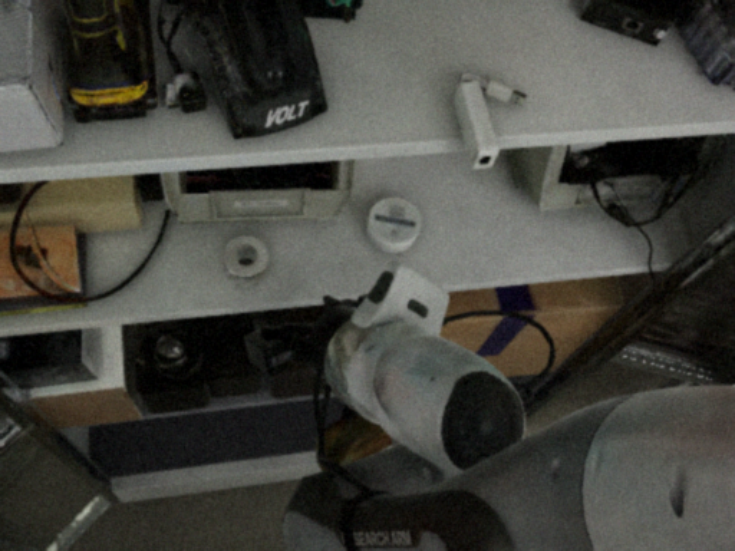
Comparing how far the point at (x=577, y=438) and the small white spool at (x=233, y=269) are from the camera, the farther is the small white spool at (x=233, y=269).
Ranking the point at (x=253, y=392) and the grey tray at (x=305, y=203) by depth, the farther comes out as the point at (x=253, y=392).
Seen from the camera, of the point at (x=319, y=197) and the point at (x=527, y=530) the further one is the point at (x=319, y=197).
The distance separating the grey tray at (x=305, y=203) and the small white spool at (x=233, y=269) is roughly 111mm.
